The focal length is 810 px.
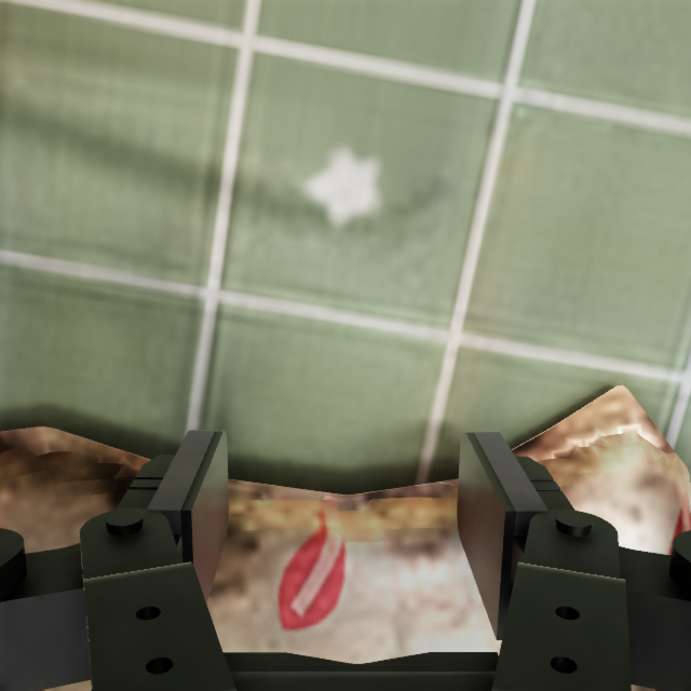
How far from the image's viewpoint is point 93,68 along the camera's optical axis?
15.3 cm

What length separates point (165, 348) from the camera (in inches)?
6.57

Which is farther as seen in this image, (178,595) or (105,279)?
(105,279)

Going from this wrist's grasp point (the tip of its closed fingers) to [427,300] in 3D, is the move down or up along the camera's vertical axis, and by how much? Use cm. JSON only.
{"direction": "up", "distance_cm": 3.6}

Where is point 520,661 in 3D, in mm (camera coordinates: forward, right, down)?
(77, 17, 30)

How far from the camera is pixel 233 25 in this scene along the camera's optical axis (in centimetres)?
15.1

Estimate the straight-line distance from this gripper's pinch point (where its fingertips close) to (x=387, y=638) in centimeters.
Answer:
3.2

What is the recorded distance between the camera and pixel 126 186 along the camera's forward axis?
158mm

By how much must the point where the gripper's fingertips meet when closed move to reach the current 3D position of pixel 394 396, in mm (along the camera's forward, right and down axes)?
(16, 11, -16)

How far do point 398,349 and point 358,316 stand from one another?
0.011 m

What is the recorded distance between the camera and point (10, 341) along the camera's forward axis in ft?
0.545

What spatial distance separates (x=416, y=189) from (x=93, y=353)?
0.074 meters

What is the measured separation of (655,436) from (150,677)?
126 mm

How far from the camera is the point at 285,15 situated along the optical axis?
0.494 feet

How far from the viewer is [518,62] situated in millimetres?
153

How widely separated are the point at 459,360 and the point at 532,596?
0.084 metres

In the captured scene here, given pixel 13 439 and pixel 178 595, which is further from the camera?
pixel 13 439

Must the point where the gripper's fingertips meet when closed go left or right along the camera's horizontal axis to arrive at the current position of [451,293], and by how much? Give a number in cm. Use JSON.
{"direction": "right", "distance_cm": 2.2}

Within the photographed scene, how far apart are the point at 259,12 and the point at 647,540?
0.127m

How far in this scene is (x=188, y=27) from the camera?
0.495 feet

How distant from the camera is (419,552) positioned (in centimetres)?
16.1

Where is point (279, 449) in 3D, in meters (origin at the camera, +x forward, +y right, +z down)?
(0.173, -0.014, 0.022)

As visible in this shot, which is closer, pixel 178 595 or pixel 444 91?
pixel 178 595

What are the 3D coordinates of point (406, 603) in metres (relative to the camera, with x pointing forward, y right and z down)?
(0.160, 0.012, 0.051)

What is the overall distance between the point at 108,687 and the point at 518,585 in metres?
0.044
